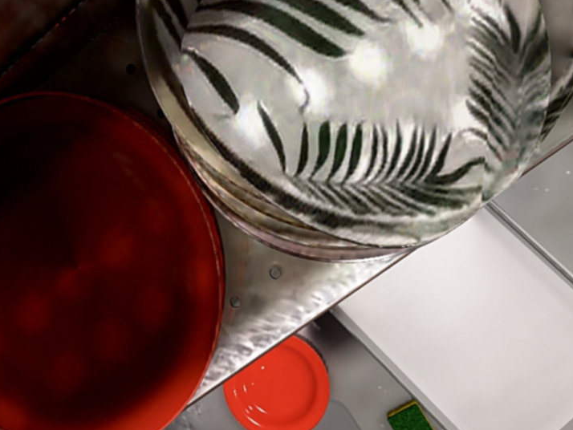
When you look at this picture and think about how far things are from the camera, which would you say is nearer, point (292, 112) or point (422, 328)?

point (292, 112)

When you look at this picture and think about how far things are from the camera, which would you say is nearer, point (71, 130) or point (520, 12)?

point (520, 12)

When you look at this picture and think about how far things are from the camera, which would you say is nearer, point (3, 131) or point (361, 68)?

point (361, 68)

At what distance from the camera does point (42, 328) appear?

30.3 centimeters

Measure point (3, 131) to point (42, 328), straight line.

14.8 centimeters

